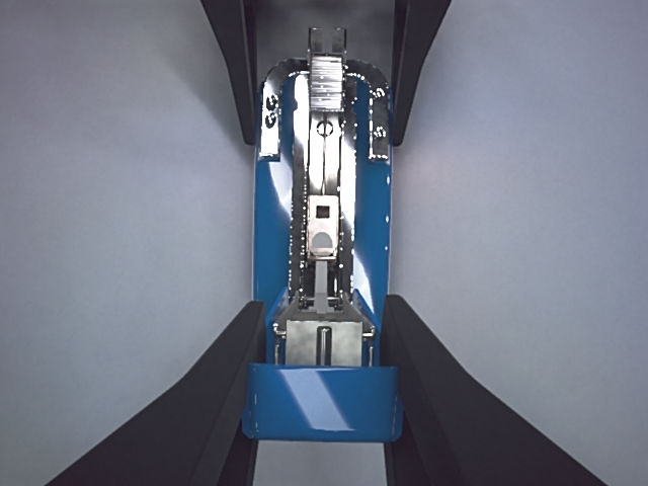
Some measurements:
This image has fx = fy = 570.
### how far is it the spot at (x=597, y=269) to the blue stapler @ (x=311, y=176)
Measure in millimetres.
123mm

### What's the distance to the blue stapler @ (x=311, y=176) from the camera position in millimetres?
218mm

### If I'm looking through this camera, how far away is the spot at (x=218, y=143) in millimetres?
248mm

